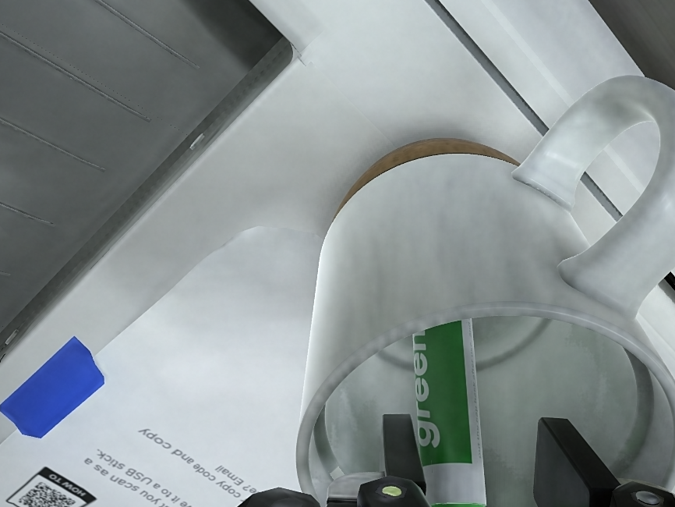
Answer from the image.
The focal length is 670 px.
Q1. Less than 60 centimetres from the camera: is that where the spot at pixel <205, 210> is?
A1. Yes

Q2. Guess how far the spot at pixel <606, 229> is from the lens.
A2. In camera coordinates, the spot at pixel <606, 229> has a depth of 24.6 centimetres.

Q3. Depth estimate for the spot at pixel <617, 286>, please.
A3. From where the picture was taken, the spot at pixel <617, 286> is about 13.8 centimetres away.

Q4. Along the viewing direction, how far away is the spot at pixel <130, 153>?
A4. The range from the camera to the spot at pixel <130, 153> is 33.8 centimetres.

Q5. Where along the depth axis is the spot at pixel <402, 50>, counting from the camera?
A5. The z-distance from the camera to the spot at pixel <402, 50> is 21.6 centimetres.

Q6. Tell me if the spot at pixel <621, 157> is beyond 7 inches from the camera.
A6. Yes

